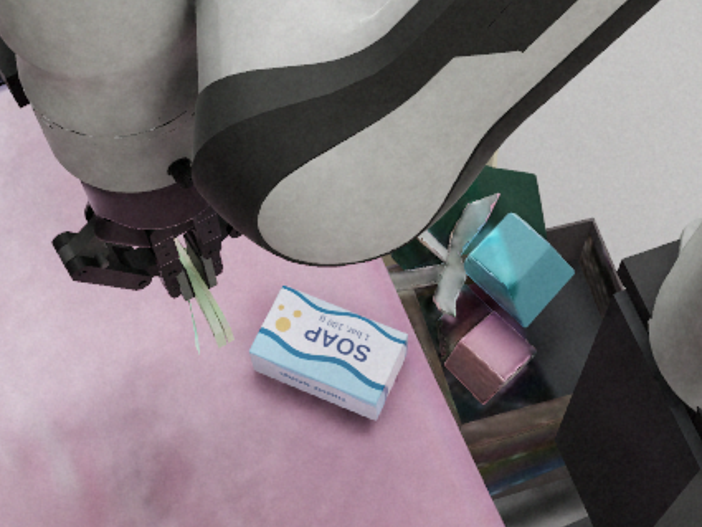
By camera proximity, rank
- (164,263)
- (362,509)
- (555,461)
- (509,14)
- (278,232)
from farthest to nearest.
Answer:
(555,461)
(362,509)
(164,263)
(278,232)
(509,14)

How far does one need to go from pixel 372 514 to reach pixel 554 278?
0.571 metres

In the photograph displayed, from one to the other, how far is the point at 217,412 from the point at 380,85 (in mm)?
517

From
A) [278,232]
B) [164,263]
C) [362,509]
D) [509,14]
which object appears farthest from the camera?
[362,509]

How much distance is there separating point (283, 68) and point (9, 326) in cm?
55.5

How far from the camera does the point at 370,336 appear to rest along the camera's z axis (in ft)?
2.776

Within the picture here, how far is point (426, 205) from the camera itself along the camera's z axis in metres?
0.426

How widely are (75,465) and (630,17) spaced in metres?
0.587

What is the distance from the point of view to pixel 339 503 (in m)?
0.833

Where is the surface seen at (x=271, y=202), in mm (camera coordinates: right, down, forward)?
(-27, -21, 413)

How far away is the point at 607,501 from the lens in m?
1.095

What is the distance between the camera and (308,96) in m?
0.392

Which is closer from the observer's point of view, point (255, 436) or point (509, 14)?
point (509, 14)

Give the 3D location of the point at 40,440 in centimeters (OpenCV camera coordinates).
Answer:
(-21.8, 12.4, 85.8)

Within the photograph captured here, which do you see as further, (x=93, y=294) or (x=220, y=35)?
(x=93, y=294)

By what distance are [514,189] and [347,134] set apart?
103.2cm

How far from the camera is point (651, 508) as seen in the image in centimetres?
97.4

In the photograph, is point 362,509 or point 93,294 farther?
point 93,294

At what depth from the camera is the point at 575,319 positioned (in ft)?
4.918

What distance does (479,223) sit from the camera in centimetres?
136.7

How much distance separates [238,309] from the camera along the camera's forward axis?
89.7 centimetres

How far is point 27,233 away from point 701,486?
53.5 cm

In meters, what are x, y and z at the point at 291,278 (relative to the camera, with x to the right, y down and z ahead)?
(-0.044, 0.011, 0.907)
